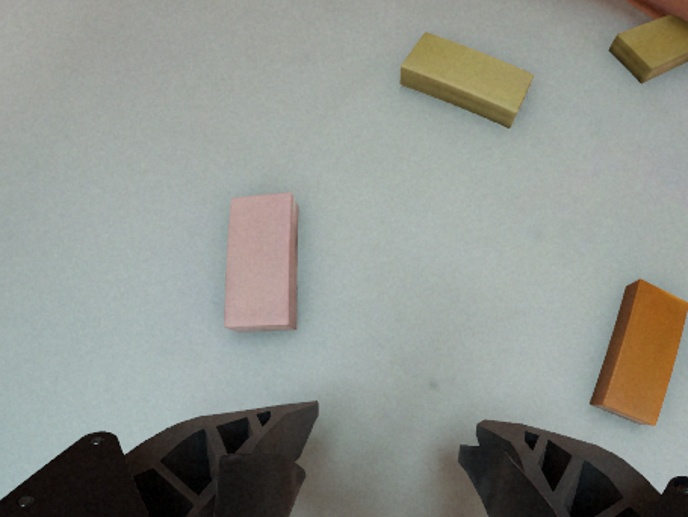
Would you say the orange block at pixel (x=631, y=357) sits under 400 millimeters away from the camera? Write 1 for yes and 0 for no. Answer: 1
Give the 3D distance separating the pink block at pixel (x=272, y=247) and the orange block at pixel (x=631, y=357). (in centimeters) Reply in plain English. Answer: Going straight from the pink block at pixel (x=272, y=247) to the orange block at pixel (x=631, y=357) covers 15.1 centimeters.
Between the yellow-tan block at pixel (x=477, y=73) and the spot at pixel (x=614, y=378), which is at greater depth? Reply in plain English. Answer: Comparing the yellow-tan block at pixel (x=477, y=73) with the spot at pixel (x=614, y=378), the object at greater depth is the yellow-tan block at pixel (x=477, y=73).
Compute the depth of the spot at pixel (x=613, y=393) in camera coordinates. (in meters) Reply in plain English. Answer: From the lens, the spot at pixel (x=613, y=393) is about 0.147 meters away.
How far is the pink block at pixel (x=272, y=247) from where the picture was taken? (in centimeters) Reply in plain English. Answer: The pink block at pixel (x=272, y=247) has a depth from the camera of 18.2 centimeters.
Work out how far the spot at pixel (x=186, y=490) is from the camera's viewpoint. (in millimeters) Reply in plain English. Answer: The z-distance from the camera to the spot at pixel (x=186, y=490) is 63 millimeters.
